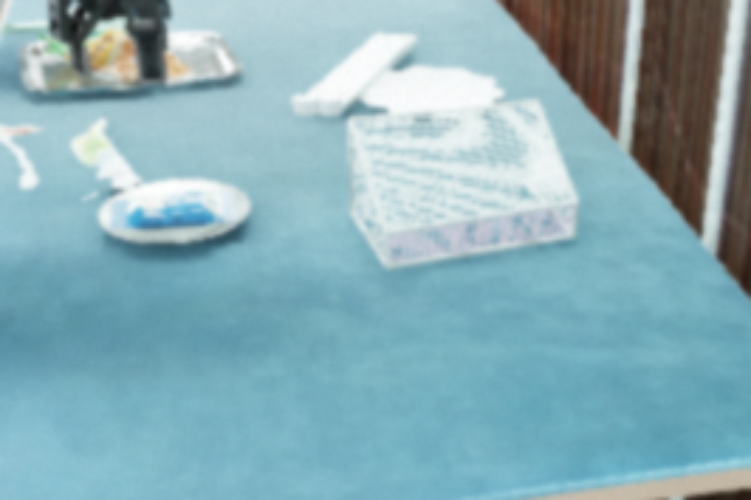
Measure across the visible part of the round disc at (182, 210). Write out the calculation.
Real span: about 13.6 cm
Edge pixels: (98, 210), (248, 210)
Span in pixels = 248 - 98 = 150 px
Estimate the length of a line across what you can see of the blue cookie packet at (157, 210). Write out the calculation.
Real span: about 11.5 cm
Edge pixels: (110, 210), (237, 210)
Span in pixels = 237 - 110 = 127 px
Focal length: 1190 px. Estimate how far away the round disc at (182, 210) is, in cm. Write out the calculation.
Depth = focal length * real span / span in pixels = 1190 * 13.6 / 150 = 107.9 cm
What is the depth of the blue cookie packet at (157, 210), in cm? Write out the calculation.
Depth = focal length * real span / span in pixels = 1190 * 11.5 / 127 = 107.8 cm
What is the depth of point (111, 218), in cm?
108.8
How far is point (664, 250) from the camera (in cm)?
110.9
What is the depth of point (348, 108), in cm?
137.9
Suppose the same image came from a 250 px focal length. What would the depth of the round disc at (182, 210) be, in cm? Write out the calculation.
Depth = focal length * real span / span in pixels = 250 * 13.6 / 150 = 22.7 cm
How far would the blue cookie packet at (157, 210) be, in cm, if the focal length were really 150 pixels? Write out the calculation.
Depth = focal length * real span / span in pixels = 150 * 11.5 / 127 = 13.6 cm
